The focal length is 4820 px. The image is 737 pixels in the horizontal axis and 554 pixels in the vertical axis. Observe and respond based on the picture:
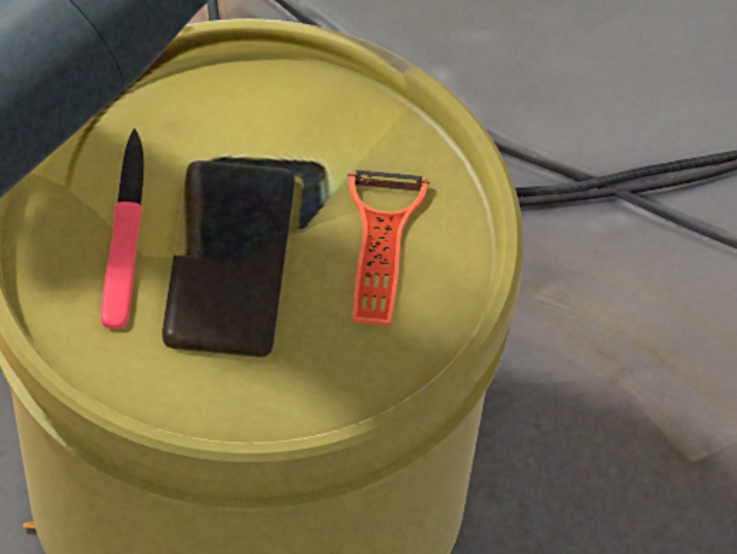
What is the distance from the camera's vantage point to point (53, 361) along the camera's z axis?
3062mm

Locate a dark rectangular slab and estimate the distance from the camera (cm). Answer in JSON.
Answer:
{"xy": [256, 209], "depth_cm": 312.7}

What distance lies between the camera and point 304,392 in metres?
3.05

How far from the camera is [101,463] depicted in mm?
3066

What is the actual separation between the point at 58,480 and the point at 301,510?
17.7cm

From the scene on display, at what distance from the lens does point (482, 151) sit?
314.2 cm

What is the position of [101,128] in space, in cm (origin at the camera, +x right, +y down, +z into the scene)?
(-17.6, -9.8, 317.2)

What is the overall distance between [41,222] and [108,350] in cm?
11.0

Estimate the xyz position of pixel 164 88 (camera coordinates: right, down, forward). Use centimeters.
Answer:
(-13.5, -12.4, 319.2)

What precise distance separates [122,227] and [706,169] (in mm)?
561

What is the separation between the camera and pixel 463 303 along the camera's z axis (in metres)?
3.10

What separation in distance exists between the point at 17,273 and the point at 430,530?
13.24 inches

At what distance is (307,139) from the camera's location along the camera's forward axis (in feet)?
10.40

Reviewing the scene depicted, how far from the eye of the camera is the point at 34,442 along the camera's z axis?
10.347 ft

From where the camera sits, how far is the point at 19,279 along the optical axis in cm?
309.9

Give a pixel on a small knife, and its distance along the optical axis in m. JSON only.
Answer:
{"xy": [118, 279], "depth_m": 3.092}
